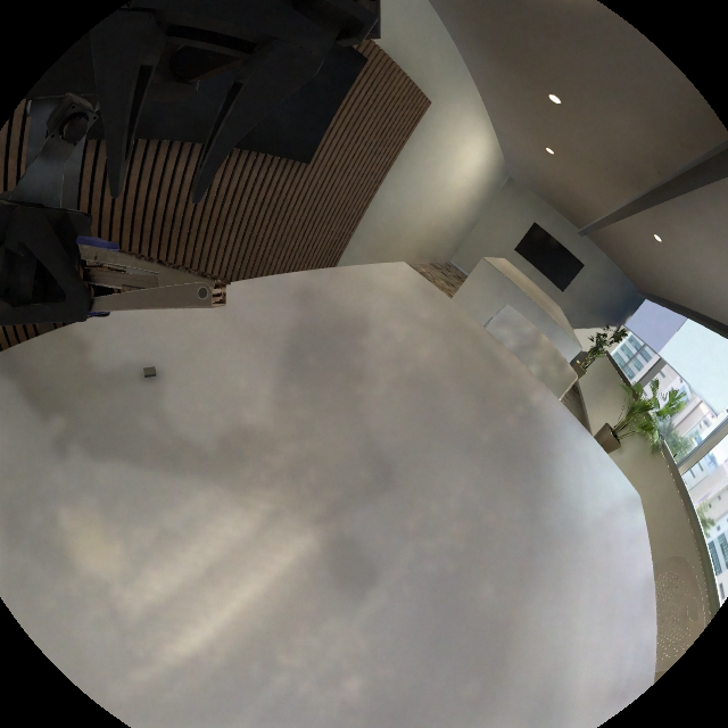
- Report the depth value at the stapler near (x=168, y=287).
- 97 mm.
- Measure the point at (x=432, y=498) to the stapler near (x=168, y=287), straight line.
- 315 mm.
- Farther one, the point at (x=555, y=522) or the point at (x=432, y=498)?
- The point at (x=555, y=522).
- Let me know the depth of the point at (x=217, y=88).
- 795 mm.
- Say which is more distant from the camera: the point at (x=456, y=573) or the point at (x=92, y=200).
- The point at (x=92, y=200).
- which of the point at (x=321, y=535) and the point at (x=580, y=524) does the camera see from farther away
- The point at (x=580, y=524).
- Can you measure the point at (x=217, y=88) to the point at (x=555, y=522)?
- 1813 mm.
